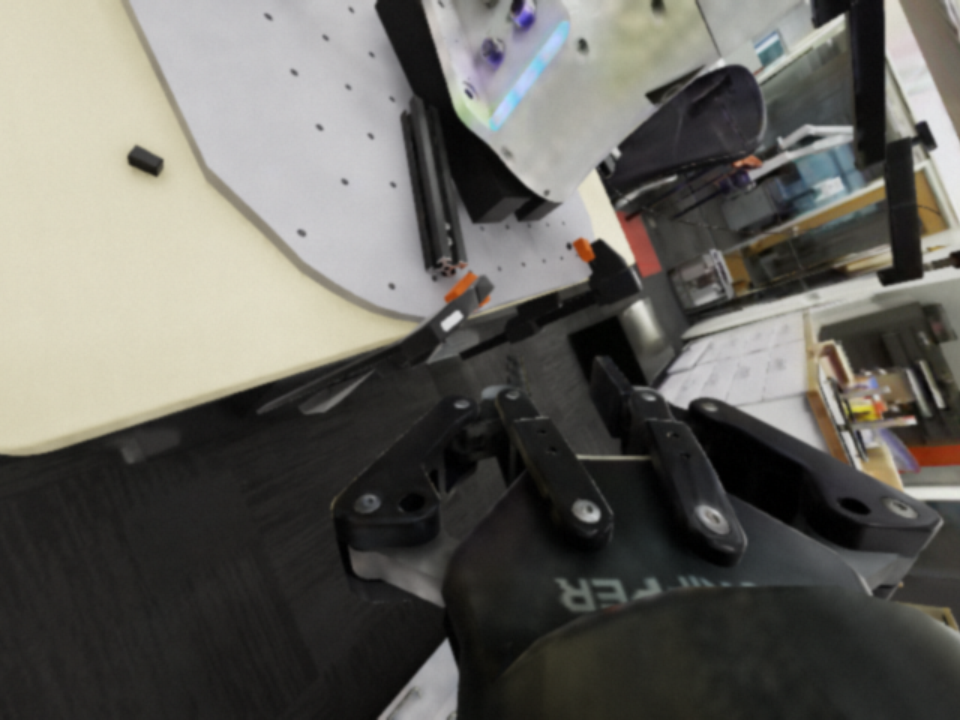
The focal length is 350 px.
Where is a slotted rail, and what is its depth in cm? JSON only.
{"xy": [432, 152], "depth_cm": 29.4}
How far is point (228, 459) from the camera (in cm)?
77.9
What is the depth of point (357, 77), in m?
0.286
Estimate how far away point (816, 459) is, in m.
0.094
